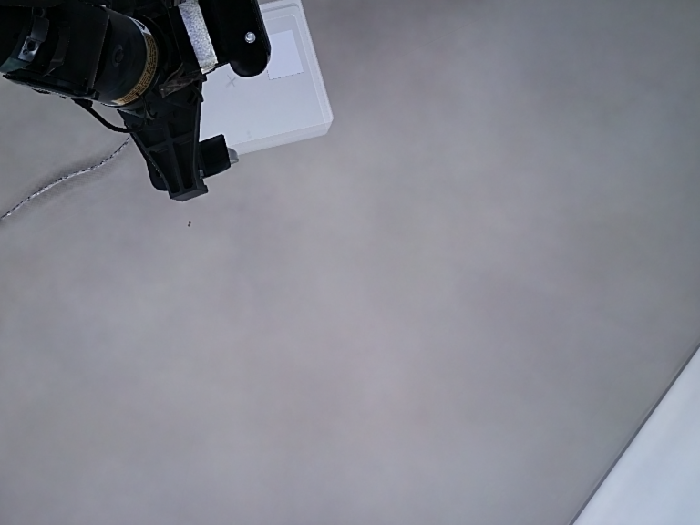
real distance the spot at pixel x=262, y=34 to the spot at pixel x=498, y=316 (m) = 0.32
depth of the spot at pixel x=262, y=34 (m) = 1.70
the spot at pixel x=694, y=511 camera depth (m) = 1.26
camera-to-spot at pixel x=10, y=287 distance (m) = 1.89
viewer distance to the spot at pixel x=498, y=316 (m) = 1.91
the spot at pixel x=129, y=27/the spot at pixel x=354, y=213 closer to camera = spot at pixel x=129, y=27
distance from camera to the spot at pixel x=400, y=332 (m) = 1.90
